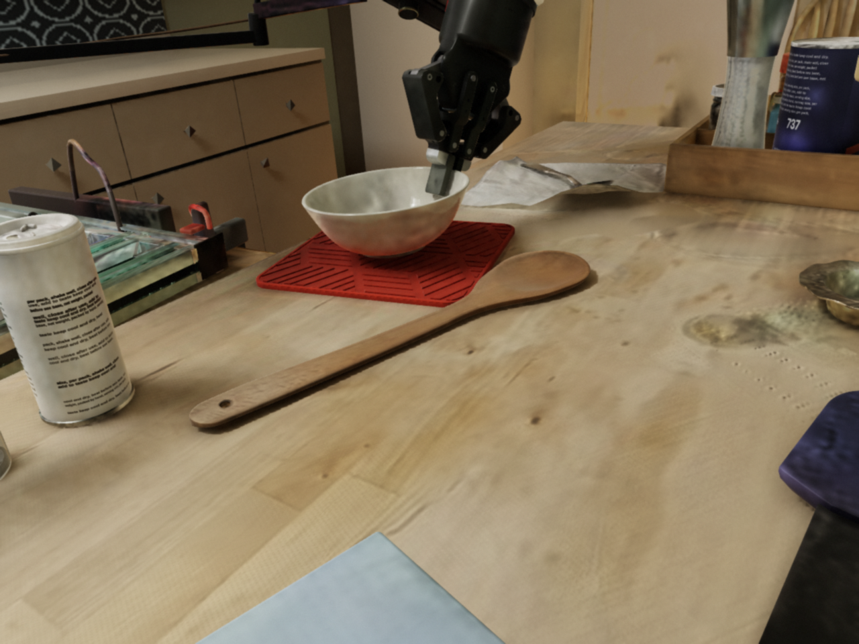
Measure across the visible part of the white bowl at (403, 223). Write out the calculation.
Real span ≈ 11.9 cm
Edge pixels: (315, 222), (460, 204)
Apparent span = √((460 - 315)² + (222 - 204)²) = 146 px
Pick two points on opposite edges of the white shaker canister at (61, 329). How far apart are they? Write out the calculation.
Real span ≈ 12.1 cm
Edge pixels: (26, 216), (90, 422)
Apparent span = √((90 - 26)² + (422 - 216)²) = 216 px
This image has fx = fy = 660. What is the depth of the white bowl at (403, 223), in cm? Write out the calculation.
Depth = focal length × real span / apparent span = 660 × 11.9 / 146 = 53.8 cm
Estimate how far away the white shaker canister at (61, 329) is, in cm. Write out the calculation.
Depth = focal length × real span / apparent span = 660 × 12.1 / 216 = 37.0 cm
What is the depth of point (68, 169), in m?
1.67
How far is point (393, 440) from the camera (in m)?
0.35
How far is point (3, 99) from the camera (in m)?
1.56
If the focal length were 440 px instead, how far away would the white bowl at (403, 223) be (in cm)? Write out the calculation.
Depth = focal length × real span / apparent span = 440 × 11.9 / 146 = 35.9 cm
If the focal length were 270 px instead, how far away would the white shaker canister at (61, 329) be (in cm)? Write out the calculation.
Depth = focal length × real span / apparent span = 270 × 12.1 / 216 = 15.1 cm
